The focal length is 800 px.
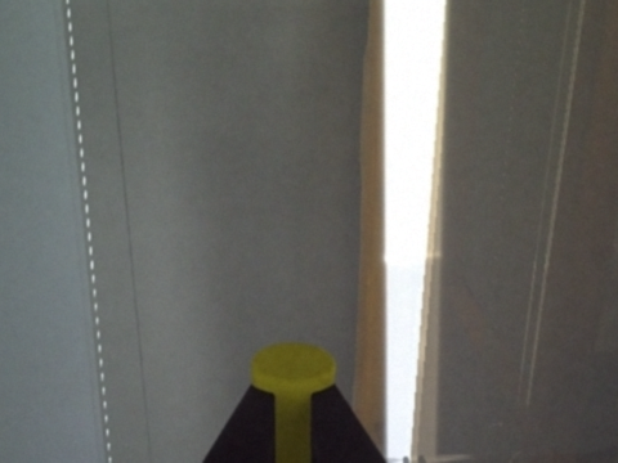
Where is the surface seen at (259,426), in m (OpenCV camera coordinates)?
(-0.006, 0.023, 0.094)

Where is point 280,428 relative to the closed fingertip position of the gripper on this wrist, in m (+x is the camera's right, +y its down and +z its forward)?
(-0.002, 0.000, -0.009)

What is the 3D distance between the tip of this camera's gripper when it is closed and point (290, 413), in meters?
0.010

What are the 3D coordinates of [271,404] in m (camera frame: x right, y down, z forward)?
(-0.005, 0.022, 0.101)

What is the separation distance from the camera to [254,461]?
0.085 meters

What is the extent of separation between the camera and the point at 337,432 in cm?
9.2

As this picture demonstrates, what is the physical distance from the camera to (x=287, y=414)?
4.18 inches

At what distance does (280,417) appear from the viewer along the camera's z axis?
106mm

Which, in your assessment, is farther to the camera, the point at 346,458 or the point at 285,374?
the point at 285,374

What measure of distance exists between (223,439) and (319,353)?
0.081ft

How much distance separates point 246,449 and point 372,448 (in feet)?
0.045

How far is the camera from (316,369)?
0.108 m

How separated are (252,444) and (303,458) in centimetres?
2.2

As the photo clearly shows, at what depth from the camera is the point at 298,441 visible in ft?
0.354

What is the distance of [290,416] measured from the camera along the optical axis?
0.106m

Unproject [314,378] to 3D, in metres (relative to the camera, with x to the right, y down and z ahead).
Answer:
(0.001, 0.019, 0.105)

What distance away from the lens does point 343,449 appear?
0.288 feet

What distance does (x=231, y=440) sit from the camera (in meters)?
0.090

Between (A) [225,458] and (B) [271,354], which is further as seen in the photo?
(B) [271,354]

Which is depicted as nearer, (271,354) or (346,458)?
(346,458)
